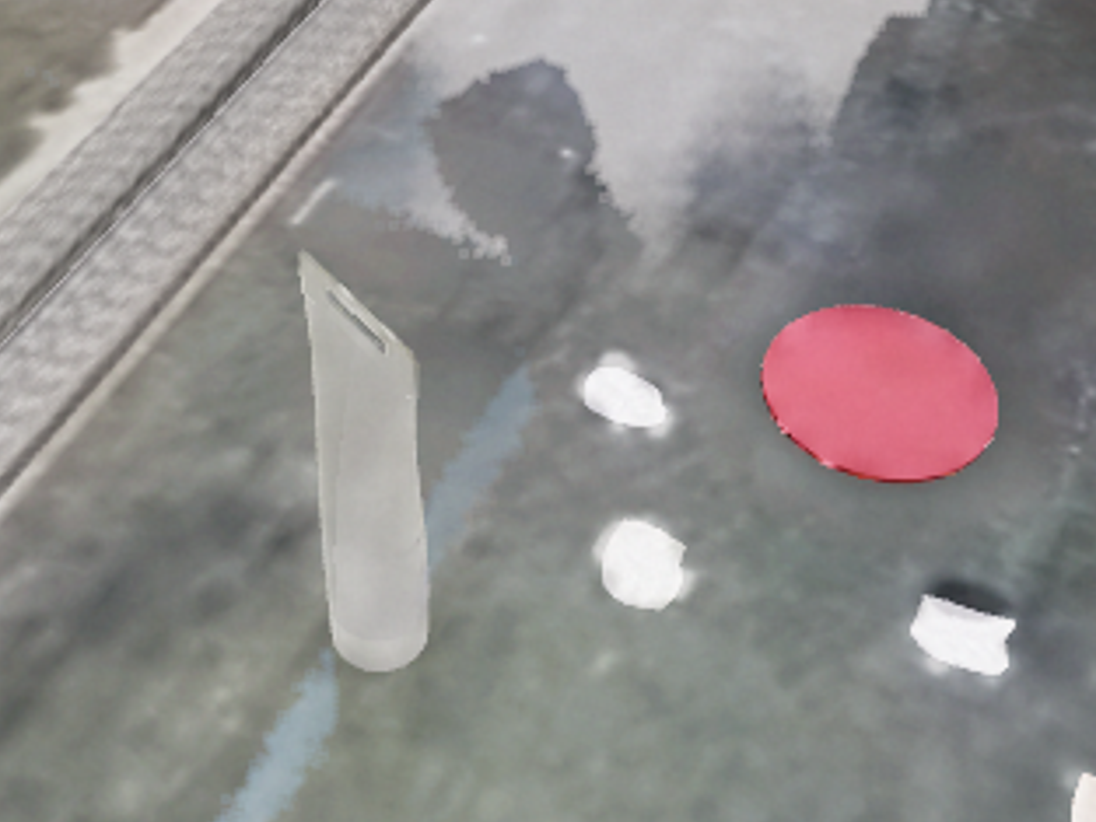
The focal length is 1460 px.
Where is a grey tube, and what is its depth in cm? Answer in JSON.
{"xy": [379, 575], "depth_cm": 45.3}
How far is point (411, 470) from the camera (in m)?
0.412
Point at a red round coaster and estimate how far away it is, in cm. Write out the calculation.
Pixel: (863, 376)
Endpoints: (767, 356), (994, 432)
Size in the image = sqrt((994 - 767)^2 + (432 - 356)^2) = 239 px
Physical size ≈ 8.9 cm
Depth = focal length * physical size / size in the image = 1460 * 8.9 / 239 = 54.4 cm
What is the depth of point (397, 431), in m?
0.400
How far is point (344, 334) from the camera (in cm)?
40.1
